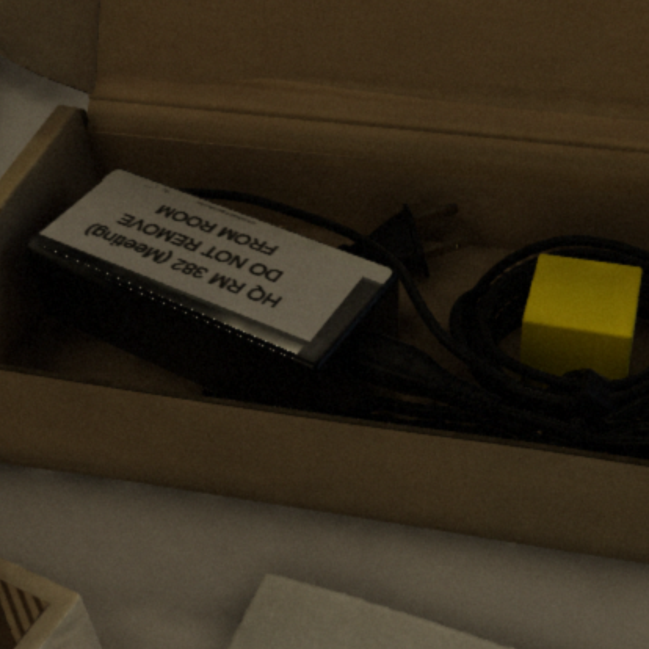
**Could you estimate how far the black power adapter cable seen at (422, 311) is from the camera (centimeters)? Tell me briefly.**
31.4 cm or so.

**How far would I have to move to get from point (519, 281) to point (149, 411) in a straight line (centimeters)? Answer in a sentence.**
I get 12.2 cm.

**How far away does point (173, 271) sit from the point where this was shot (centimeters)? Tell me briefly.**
32.7 cm, roughly.

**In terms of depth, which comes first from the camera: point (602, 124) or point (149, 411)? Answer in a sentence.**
That's point (149, 411).

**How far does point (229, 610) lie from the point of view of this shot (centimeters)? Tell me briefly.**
Depth: 28.8 cm.

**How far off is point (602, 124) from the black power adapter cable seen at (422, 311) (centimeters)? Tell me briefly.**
9.0 cm or so.

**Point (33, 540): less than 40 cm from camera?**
Yep.

